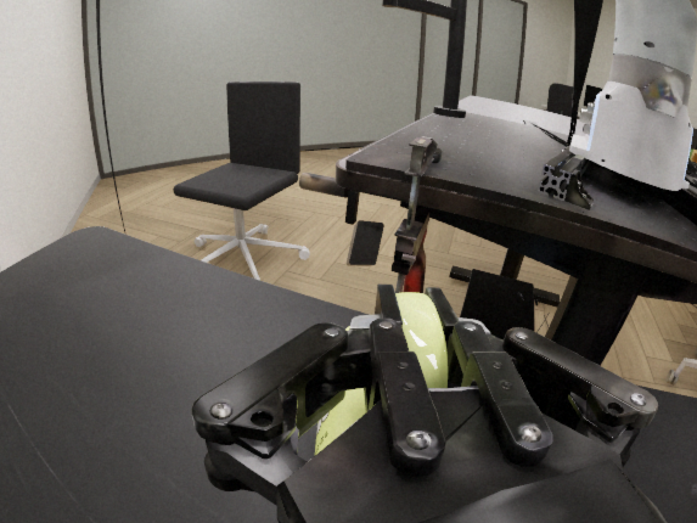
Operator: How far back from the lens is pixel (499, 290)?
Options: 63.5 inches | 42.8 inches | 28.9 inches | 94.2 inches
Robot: 42.8 inches
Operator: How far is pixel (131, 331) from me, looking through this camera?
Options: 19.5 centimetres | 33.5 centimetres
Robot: 33.5 centimetres
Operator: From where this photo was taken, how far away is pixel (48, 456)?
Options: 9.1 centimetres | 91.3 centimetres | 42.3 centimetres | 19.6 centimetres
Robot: 19.6 centimetres
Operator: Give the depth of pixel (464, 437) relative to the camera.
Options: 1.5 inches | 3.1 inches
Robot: 3.1 inches
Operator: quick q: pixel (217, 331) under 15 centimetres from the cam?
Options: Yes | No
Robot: No
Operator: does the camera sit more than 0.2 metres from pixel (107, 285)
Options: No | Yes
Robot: Yes
